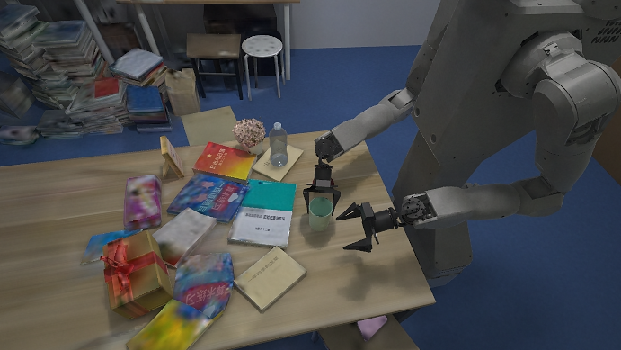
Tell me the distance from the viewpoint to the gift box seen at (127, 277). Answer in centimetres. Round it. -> 84
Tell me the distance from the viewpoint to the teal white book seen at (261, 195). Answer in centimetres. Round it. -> 116
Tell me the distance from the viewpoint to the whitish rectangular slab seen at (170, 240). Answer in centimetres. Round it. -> 101
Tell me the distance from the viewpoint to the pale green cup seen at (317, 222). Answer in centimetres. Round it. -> 100
